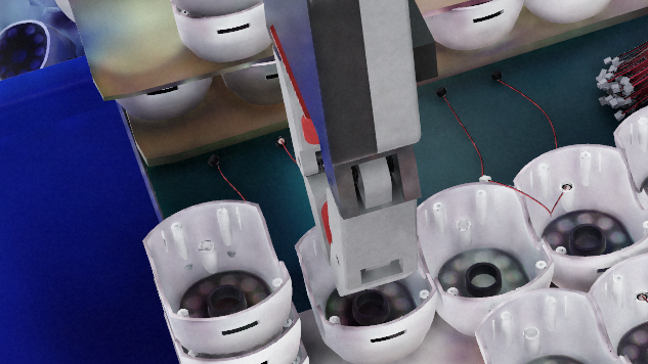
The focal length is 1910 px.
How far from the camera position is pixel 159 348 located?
1.572 meters

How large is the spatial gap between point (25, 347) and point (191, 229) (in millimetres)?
581

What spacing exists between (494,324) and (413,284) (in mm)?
73

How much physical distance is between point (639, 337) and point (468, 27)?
0.230 meters

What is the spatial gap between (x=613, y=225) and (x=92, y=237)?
53.1cm

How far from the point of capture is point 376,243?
89.7cm

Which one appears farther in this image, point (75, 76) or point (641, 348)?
point (75, 76)

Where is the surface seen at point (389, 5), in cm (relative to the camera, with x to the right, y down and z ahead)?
(2.6, -7.1, 76.7)

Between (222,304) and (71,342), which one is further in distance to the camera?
(71,342)

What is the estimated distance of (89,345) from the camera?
154.2 centimetres

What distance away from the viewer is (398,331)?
973mm

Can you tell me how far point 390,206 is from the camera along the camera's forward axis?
869mm

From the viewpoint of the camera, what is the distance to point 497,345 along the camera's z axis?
975 mm

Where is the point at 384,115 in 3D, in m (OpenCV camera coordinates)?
(0.026, -0.028, 0.810)

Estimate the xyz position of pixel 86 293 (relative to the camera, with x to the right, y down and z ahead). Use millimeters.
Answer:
(-186, 88, 1497)

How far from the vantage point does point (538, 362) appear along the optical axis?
985 millimetres

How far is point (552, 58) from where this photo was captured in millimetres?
1140

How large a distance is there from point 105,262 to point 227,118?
383 mm

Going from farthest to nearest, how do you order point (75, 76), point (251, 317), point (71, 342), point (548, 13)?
point (71, 342)
point (75, 76)
point (548, 13)
point (251, 317)

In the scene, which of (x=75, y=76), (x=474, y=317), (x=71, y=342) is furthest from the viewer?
(x=71, y=342)

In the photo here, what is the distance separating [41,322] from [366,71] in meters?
0.770

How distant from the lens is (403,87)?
2.631 feet

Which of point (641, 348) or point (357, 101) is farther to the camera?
point (641, 348)
